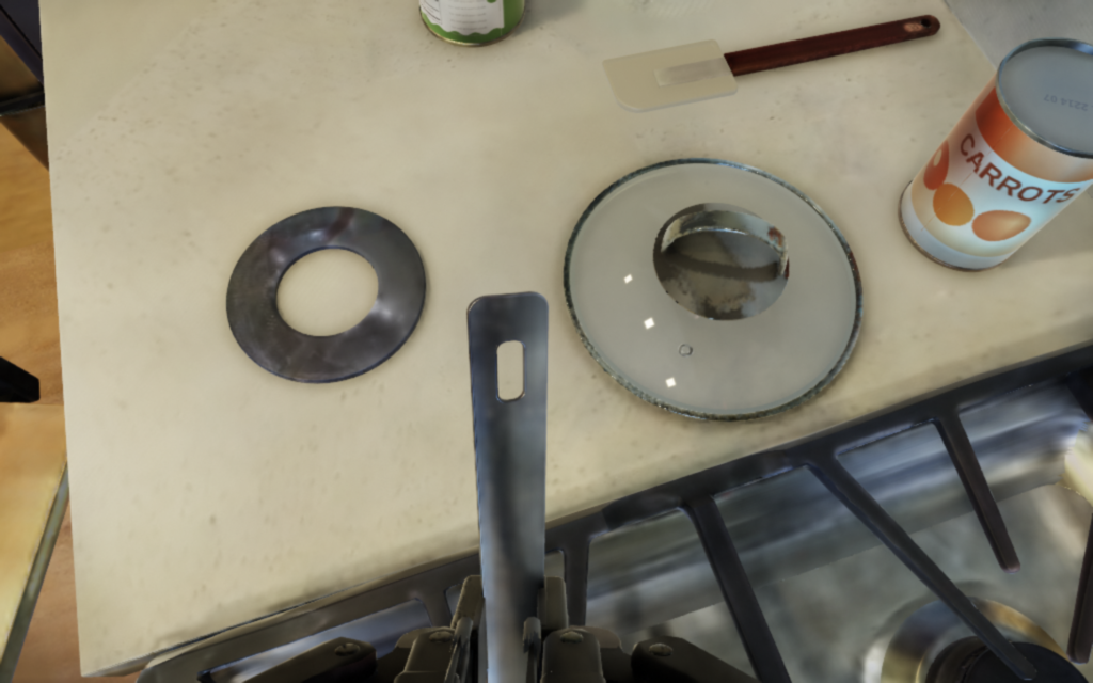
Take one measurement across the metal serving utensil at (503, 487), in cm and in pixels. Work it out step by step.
Physical size: about 1.8 cm
Edge pixels: (476, 487), (545, 487)
Apparent size = 545 - 476 = 69 px
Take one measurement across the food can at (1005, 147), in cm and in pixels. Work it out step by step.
Physical size: about 7.1 cm
Edge pixels: (962, 115), (1073, 200)
Apparent size = sqrt((1073 - 962)^2 + (200 - 115)^2) = 140 px
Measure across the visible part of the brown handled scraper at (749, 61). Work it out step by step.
Physical size: about 24.3 cm
Edge pixels: (610, 88), (940, 25)
Apparent size = sqrt((940 - 610)^2 + (88 - 25)^2) = 336 px
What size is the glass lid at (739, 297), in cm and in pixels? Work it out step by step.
Physical size: about 17.6 cm
Edge pixels: (568, 241), (857, 337)
Apparent size = sqrt((857 - 568)^2 + (337 - 241)^2) = 305 px
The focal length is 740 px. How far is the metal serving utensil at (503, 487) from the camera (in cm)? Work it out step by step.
Distance from the camera = focal length * physical size / apparent size = 740 * 1.8 / 69 = 19.3 cm
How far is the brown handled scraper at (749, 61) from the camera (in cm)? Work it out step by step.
Distance from the camera = focal length * physical size / apparent size = 740 * 24.3 / 336 = 53.5 cm
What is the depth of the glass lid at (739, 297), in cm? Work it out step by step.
Distance from the camera = focal length * physical size / apparent size = 740 * 17.6 / 305 = 42.7 cm
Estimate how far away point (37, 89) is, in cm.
84.6
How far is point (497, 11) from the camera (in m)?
0.499
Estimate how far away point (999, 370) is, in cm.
37.7
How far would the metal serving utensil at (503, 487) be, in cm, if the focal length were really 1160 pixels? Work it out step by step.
Distance from the camera = focal length * physical size / apparent size = 1160 * 1.8 / 69 = 30.3 cm
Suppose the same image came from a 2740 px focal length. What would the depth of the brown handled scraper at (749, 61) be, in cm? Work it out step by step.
Distance from the camera = focal length * physical size / apparent size = 2740 * 24.3 / 336 = 198.2 cm
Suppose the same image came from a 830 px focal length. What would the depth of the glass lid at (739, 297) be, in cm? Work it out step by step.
Distance from the camera = focal length * physical size / apparent size = 830 * 17.6 / 305 = 47.9 cm
